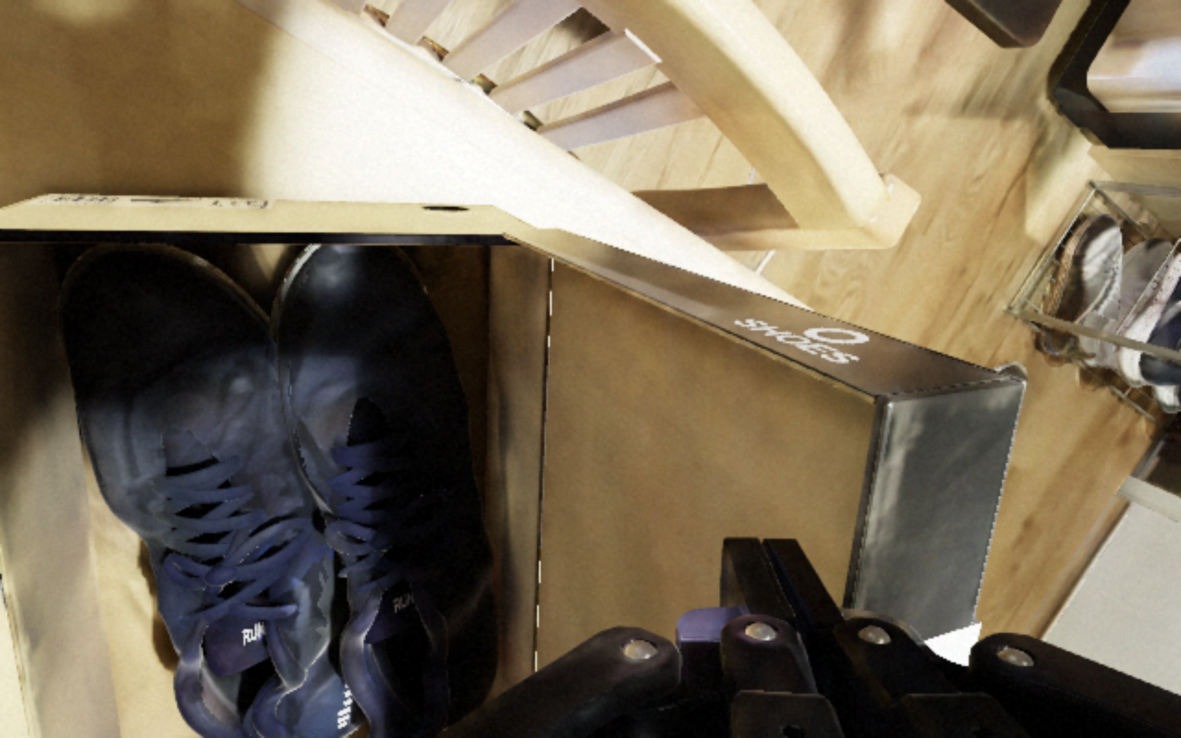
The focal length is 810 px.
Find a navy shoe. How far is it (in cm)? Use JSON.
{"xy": [364, 347], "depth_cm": 40.2}
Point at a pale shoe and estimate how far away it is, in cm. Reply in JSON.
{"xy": [1102, 240], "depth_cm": 154.3}
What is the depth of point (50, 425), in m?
0.378
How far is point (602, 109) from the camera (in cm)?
53.2
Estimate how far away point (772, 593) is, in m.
0.138
